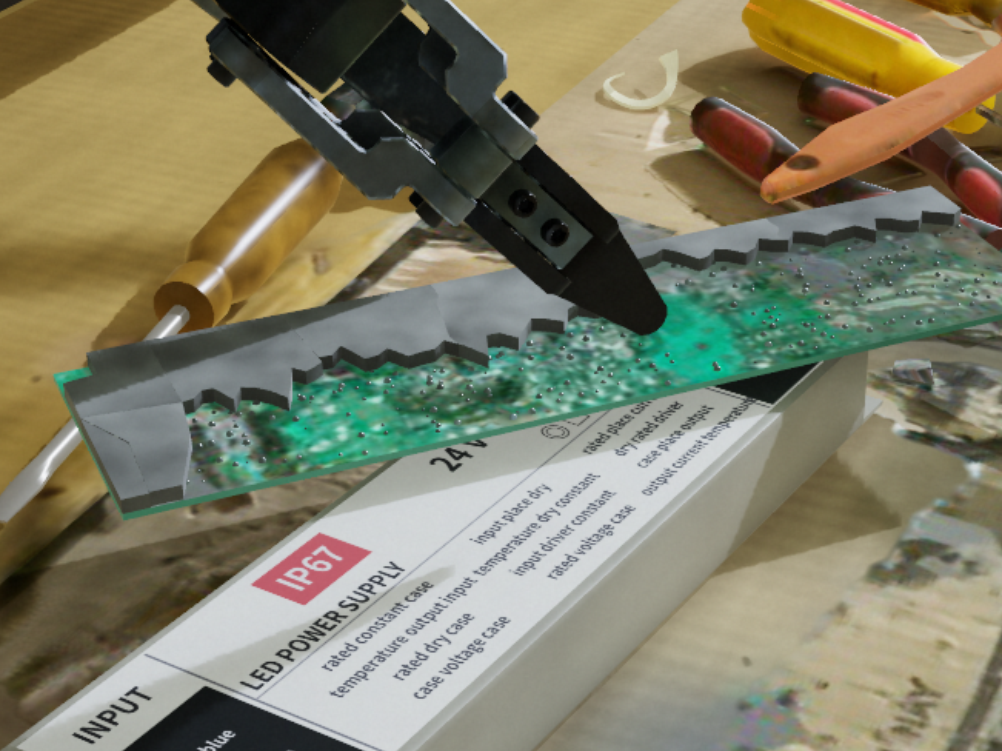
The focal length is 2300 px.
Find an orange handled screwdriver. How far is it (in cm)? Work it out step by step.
Position in the image: (260, 216)
Edge pixels: (205, 224), (267, 280)
Span in the image = √((267 − 205)² + (280 − 224)²) = 84 px
Real span ≈ 2.2 cm
Distance from the camera = focal length × real span ÷ span in the image = 2300 × 2.2 ÷ 84 = 60.2 cm
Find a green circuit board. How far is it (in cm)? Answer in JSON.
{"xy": [704, 342], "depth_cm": 52.8}
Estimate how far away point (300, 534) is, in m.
0.470
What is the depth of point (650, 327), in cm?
48.1
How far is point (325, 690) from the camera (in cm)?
42.5
